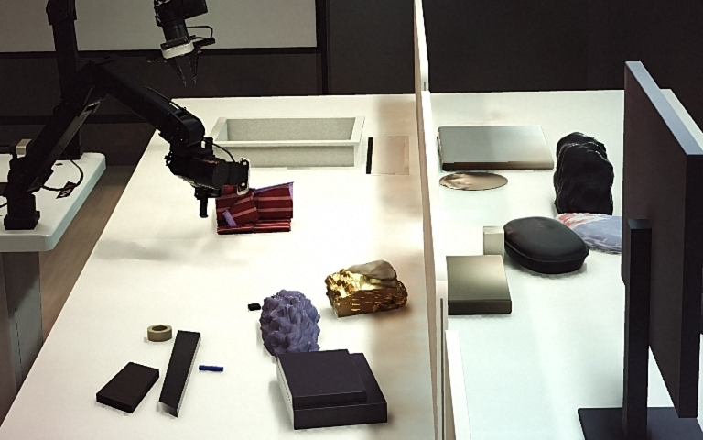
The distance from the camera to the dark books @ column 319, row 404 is 2.80 metres.
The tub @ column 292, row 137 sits 4.58 metres from the camera.
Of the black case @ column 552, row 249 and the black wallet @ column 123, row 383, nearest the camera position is the black wallet.
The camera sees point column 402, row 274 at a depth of 3.53 metres.
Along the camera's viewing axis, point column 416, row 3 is 4.54 metres out.
